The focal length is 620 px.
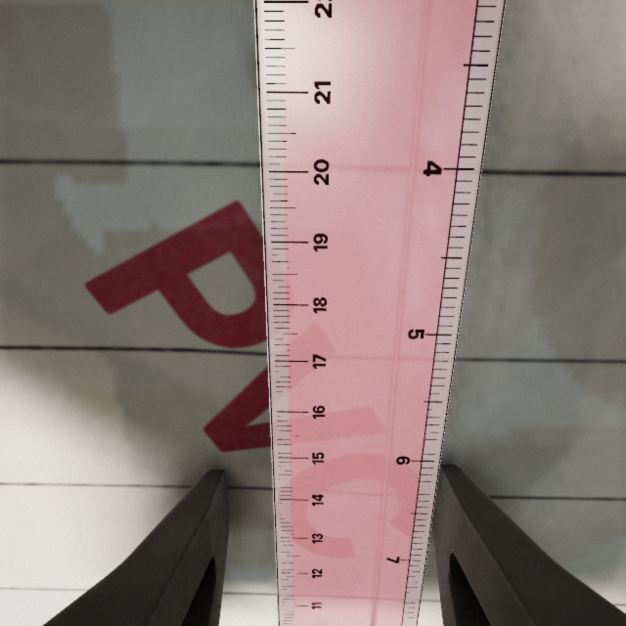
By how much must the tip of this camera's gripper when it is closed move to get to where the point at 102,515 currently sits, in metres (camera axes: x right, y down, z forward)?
(-0.043, 0.005, 0.004)

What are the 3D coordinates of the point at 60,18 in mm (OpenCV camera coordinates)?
(-31, -36, 75)

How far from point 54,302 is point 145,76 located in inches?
1.48

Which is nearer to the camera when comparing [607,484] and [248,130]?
[248,130]

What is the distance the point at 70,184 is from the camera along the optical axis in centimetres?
8.5

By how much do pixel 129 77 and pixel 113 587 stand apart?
0.062 m

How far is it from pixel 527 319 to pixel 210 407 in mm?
53

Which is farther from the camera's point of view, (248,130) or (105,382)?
(105,382)

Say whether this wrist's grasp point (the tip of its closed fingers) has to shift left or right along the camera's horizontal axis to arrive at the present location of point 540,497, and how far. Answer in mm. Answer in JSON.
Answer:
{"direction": "right", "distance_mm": 38}

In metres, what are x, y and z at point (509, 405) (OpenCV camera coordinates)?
(0.032, 0.015, 0.102)

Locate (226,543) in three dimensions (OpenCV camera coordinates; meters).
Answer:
(-0.016, 0.042, 0.113)

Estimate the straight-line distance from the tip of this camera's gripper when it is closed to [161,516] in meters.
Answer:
0.033

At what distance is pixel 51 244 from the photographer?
0.090 m

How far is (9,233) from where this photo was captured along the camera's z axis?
0.089m

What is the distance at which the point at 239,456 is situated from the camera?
0.109 m

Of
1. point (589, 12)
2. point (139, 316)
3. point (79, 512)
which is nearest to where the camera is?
point (589, 12)

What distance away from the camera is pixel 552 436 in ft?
0.346

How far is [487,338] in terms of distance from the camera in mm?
96

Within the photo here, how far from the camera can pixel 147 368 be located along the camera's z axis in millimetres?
100

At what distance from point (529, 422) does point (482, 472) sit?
13 mm

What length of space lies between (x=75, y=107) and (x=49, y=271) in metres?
0.025

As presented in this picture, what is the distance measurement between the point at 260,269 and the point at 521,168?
3.9cm

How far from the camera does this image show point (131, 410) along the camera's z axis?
0.343 ft

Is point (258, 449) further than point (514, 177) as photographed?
Yes

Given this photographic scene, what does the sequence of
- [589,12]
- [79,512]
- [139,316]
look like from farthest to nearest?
[79,512] > [139,316] > [589,12]

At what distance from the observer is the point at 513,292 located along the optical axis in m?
0.092
